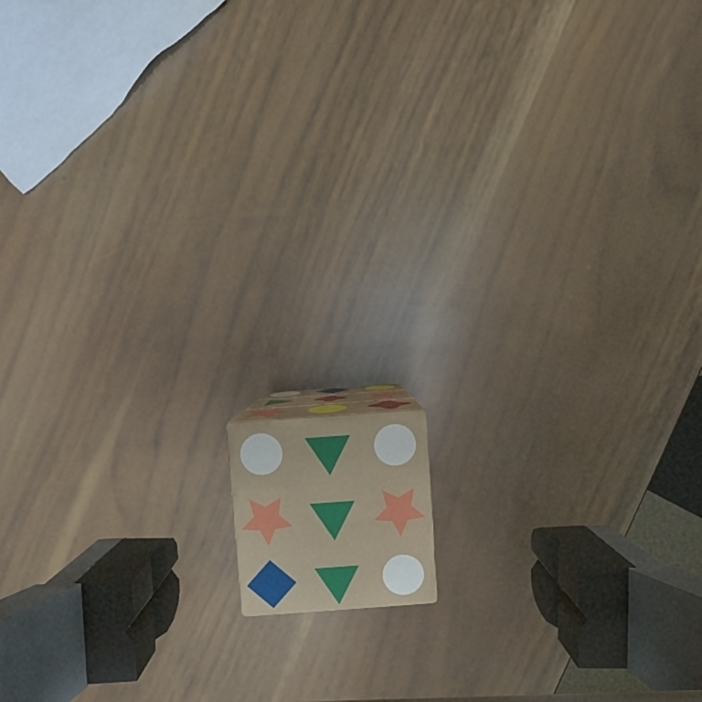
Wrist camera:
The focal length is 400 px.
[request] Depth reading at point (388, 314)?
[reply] 164 millimeters
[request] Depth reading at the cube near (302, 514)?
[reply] 110 millimeters
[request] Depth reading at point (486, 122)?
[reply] 161 millimeters
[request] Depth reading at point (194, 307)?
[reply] 163 millimeters
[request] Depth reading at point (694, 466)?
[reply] 405 millimeters
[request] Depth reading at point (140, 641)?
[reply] 68 millimeters
